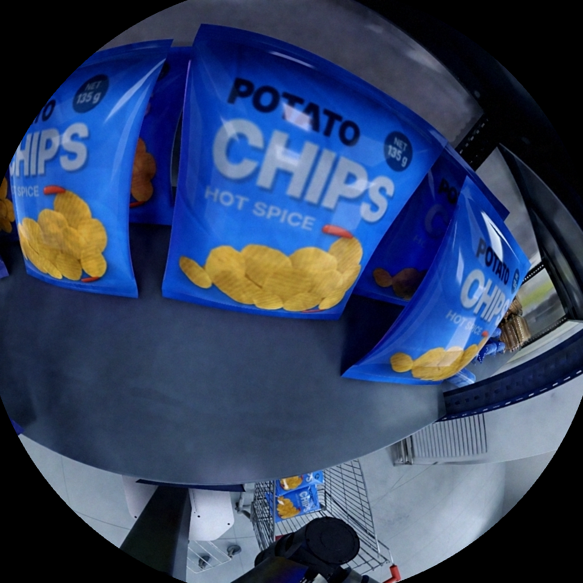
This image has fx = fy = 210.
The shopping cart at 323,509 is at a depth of 65.5 cm.
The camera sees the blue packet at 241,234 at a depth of 13.5 cm.
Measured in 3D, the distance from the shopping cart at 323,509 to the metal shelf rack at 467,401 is 101.1 cm.
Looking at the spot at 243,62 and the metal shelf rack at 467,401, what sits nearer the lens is the spot at 243,62.
